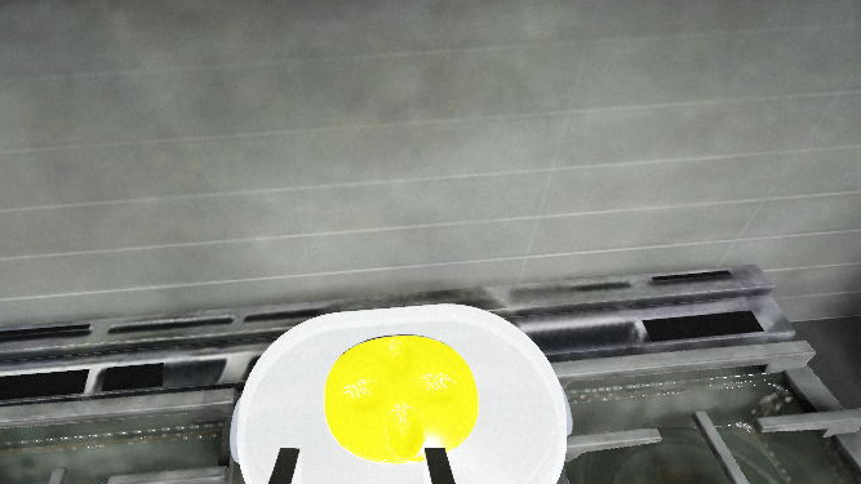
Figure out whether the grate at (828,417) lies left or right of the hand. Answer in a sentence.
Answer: Relative to the gripper, the grate at (828,417) is on the right.
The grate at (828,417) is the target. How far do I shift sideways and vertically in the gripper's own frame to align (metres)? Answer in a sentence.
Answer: To line the gripper up with the grate at (828,417) in its own frame, it should move 0.35 metres right and 0.07 metres down.
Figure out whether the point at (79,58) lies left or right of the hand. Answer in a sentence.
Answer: Relative to the gripper, the point at (79,58) is on the left.
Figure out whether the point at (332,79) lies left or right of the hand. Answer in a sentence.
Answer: Relative to the gripper, the point at (332,79) is on the left.
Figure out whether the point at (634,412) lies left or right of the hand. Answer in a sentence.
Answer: Relative to the gripper, the point at (634,412) is on the right.
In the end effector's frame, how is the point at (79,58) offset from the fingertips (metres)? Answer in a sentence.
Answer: The TCP reaches the point at (79,58) after a tool-frame translation of 0.17 metres left, 0.17 metres up and 0.13 metres forward.
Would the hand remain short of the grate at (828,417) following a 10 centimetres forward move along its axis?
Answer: yes
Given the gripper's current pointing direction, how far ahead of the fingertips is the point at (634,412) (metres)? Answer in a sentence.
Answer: The along-axis distance from the fingertips to the point at (634,412) works out to 0.24 metres.
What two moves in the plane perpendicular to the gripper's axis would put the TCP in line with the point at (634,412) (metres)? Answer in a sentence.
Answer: The sideways and vertical offset from the gripper's axis to the point at (634,412) is 0.24 metres right and 0.10 metres down.
